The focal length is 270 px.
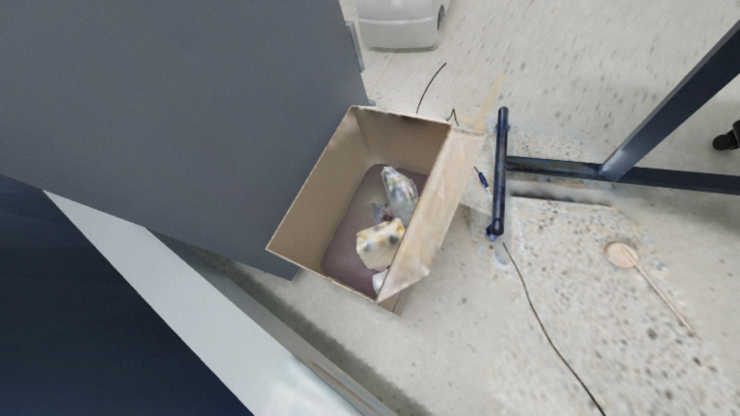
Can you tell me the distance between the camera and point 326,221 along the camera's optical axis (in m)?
0.782

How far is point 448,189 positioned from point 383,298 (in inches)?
10.54

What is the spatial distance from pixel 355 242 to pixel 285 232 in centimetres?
22.6

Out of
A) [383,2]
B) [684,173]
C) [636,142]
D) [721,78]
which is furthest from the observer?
[383,2]

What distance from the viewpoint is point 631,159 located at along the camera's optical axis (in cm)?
67.9

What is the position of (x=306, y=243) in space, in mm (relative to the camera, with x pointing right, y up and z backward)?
(-172, -96, -724)

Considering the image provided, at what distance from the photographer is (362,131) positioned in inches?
31.52

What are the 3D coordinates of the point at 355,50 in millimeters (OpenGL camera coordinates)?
(-40, 420, -707)

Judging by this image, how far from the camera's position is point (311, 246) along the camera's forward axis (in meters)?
0.751

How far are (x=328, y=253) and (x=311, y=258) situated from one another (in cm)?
5.1

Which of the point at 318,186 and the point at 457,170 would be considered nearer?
the point at 457,170

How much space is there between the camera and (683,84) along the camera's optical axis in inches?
19.83

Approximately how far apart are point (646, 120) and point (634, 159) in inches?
4.53

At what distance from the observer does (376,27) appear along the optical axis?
124.6 cm

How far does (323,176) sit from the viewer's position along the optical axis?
698 mm

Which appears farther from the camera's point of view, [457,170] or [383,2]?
[383,2]

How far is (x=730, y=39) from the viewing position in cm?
42.1
